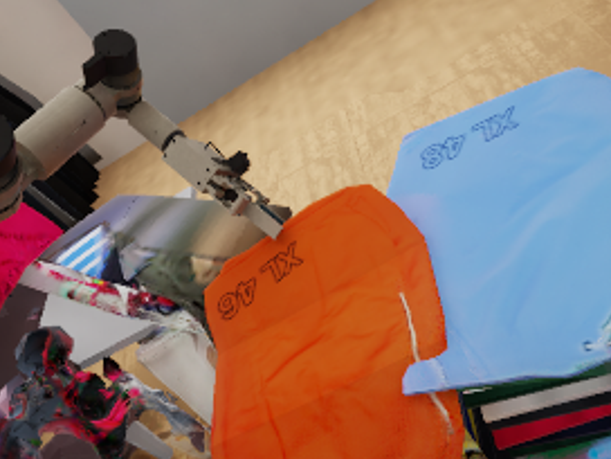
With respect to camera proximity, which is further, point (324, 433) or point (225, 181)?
point (225, 181)

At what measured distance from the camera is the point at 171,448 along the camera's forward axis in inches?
62.13

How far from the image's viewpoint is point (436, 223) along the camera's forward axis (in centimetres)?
77.1

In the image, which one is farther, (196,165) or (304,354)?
(196,165)

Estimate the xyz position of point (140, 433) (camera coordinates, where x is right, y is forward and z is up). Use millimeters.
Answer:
(-385, 1489, -474)

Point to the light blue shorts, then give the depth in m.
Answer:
(551, 268), 0.640 m

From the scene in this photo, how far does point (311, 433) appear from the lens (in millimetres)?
679

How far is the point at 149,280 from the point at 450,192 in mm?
649

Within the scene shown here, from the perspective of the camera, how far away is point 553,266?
64.0 cm

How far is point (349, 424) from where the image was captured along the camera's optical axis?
0.663 meters

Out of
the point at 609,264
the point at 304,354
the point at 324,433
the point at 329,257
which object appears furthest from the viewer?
the point at 329,257

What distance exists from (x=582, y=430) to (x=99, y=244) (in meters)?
1.021

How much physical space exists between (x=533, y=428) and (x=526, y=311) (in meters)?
0.205

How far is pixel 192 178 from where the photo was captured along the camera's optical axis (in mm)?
880

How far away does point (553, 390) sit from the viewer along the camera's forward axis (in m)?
0.704

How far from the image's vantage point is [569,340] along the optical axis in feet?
1.894

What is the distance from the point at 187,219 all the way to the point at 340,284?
1.866ft

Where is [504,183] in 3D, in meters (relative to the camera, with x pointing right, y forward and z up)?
(0.233, 0.756, 0.054)

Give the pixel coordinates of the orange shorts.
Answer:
(329, 412)
